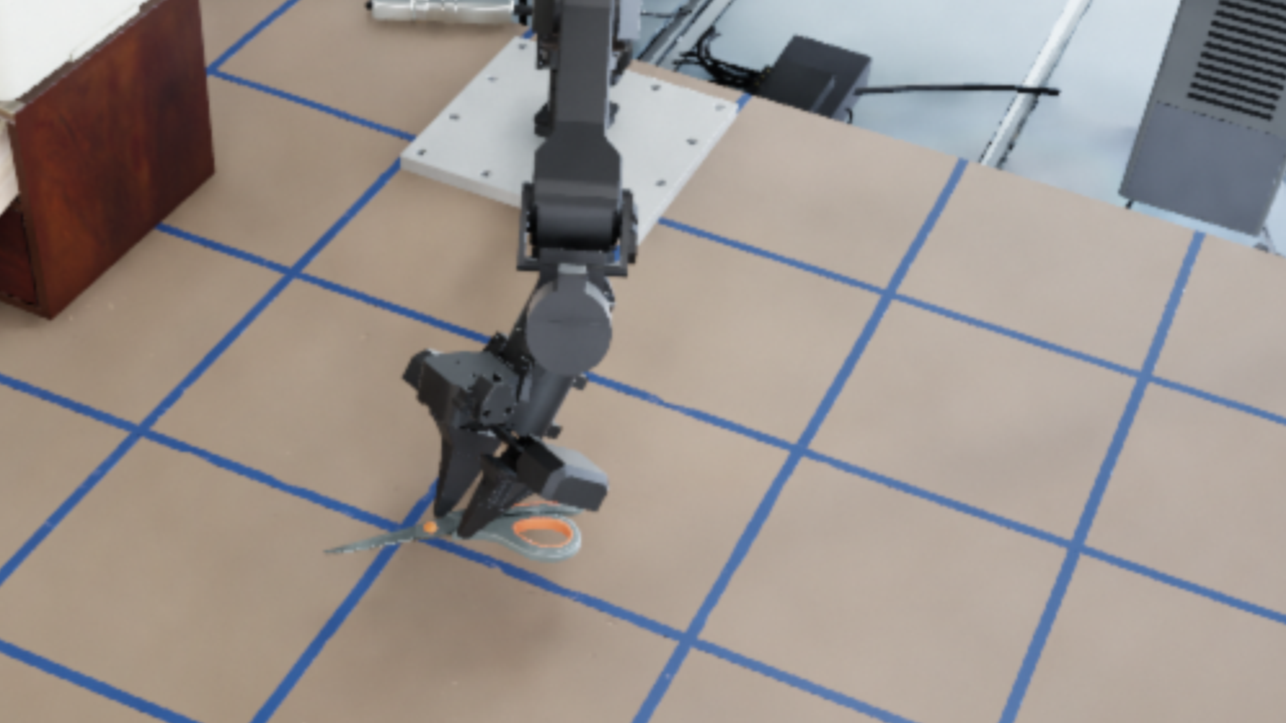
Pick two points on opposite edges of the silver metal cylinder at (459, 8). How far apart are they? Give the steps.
Real span ≈ 14.7 cm
Endpoints: (372, 5), (513, 10)
Apparent span = √((513 − 372)² + (10 − 5)²) = 141 px
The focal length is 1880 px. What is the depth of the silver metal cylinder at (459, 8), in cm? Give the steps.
Distance from the camera = focal length × real span / apparent span = 1880 × 14.7 / 141 = 196.0 cm
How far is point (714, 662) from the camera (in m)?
1.394
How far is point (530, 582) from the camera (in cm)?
143.8
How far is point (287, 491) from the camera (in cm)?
148.9
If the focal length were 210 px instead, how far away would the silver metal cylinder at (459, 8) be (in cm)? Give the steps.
Distance from the camera = focal length × real span / apparent span = 210 × 14.7 / 141 = 21.9 cm
